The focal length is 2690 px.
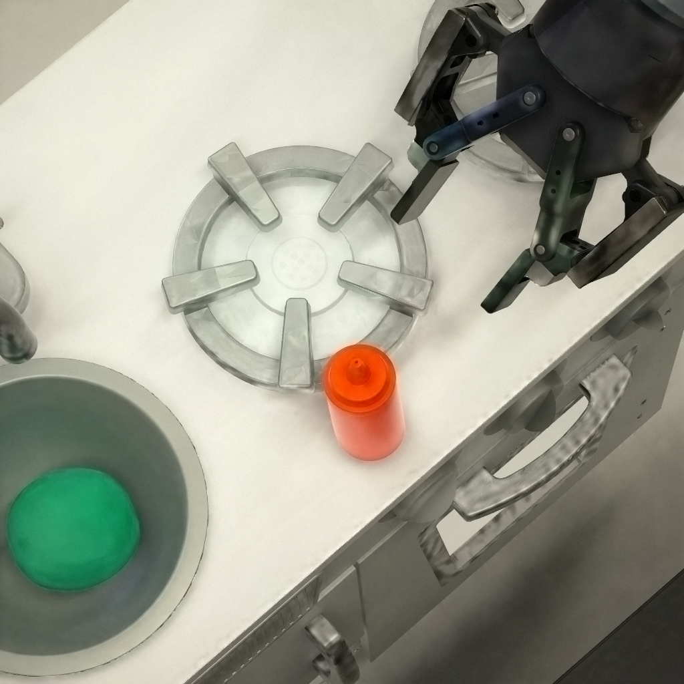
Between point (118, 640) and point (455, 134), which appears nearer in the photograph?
point (455, 134)

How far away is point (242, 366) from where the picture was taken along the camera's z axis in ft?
4.497

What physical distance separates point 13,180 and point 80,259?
58mm

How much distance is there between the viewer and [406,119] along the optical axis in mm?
1253

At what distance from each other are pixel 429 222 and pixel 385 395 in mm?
149

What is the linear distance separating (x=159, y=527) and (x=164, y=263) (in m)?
0.137

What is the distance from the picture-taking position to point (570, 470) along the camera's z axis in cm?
169.5

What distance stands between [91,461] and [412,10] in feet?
0.968

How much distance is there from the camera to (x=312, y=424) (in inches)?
54.03

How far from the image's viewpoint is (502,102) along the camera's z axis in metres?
1.223

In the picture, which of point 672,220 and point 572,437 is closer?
point 672,220

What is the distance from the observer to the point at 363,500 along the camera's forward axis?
1.360 meters

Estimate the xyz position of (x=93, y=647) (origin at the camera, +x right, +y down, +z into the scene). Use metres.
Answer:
(-0.123, 0.152, 1.338)

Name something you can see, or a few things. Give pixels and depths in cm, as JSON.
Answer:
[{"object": "red sauce bottle", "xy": [363, 423], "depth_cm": 129.9}]

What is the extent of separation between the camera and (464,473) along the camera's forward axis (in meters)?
1.458

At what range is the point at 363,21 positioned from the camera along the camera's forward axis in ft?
4.718

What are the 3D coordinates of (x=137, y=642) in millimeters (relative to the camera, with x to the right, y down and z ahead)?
(-102, 149, 1339)

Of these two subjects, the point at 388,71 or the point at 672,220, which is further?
the point at 388,71
